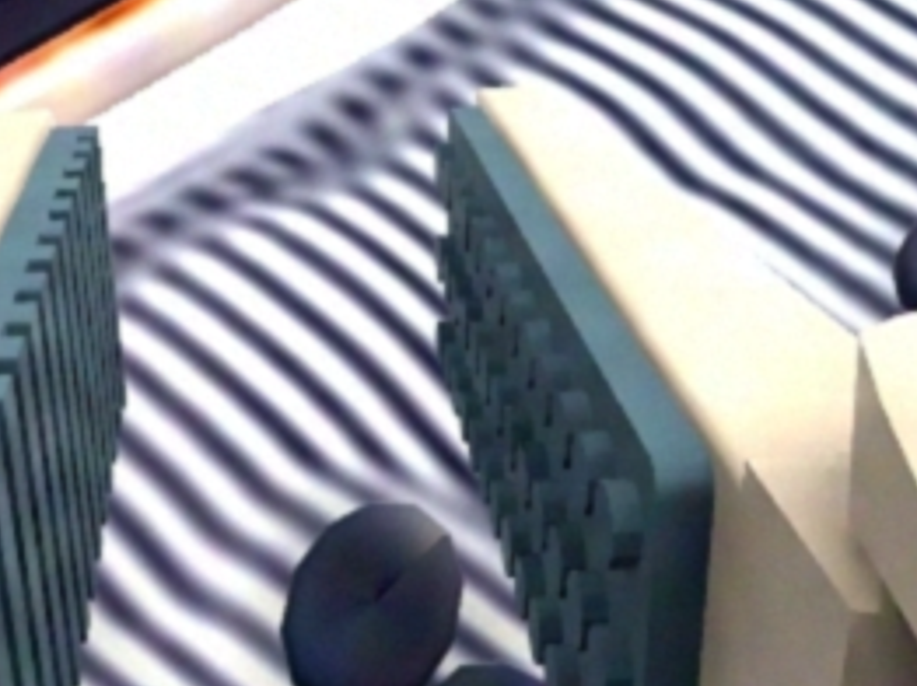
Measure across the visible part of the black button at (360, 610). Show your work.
Real size ≈ 1.4 cm
Endpoints: (287, 598), (458, 626)
Size in the image = sqrt((458 - 287)^2 + (626 - 598)^2) = 173 px
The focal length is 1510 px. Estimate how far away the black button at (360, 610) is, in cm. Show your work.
Depth = focal length * real size / size in the image = 1510 * 1.4 / 173 = 12.2 cm
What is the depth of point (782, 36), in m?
0.16
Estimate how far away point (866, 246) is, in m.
0.15
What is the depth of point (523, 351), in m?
0.07
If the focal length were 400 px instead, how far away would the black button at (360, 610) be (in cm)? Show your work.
Depth = focal length * real size / size in the image = 400 * 1.4 / 173 = 3.2 cm
